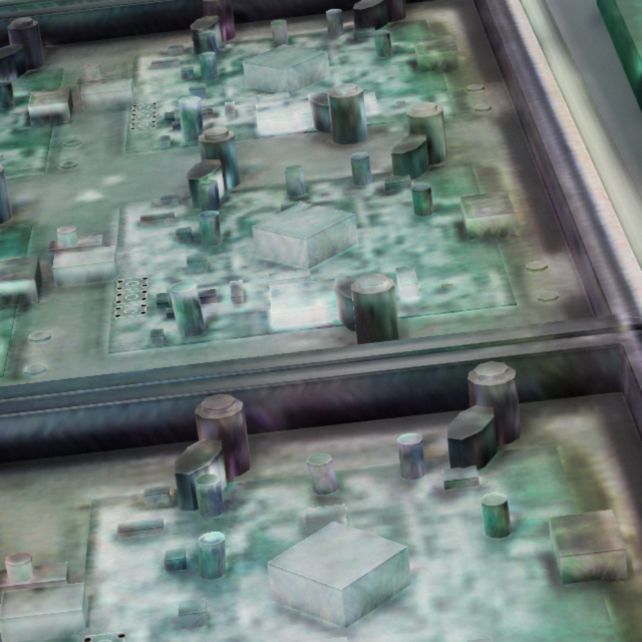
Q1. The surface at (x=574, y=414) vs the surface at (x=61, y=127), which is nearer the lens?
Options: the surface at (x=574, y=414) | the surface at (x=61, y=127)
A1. the surface at (x=574, y=414)

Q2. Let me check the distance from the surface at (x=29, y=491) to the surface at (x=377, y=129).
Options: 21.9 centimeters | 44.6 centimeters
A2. 21.9 centimeters

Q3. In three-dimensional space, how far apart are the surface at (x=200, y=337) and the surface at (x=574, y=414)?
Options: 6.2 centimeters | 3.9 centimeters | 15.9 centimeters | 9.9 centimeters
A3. 9.9 centimeters

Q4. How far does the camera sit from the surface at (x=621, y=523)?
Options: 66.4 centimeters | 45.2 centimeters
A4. 45.2 centimeters

